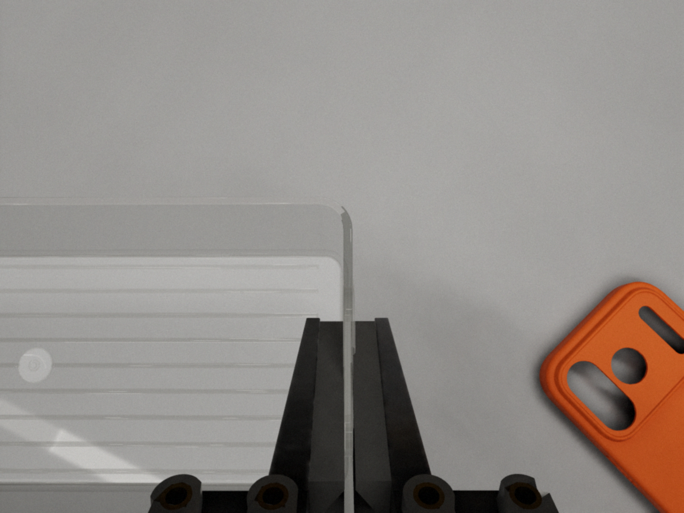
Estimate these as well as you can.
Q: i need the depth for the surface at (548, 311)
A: 0.257 m.
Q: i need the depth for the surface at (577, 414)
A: 0.236 m.
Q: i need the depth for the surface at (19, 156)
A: 0.279 m.
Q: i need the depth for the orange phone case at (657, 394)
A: 0.235 m.
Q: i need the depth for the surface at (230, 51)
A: 0.289 m.
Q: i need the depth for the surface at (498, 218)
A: 0.267 m.
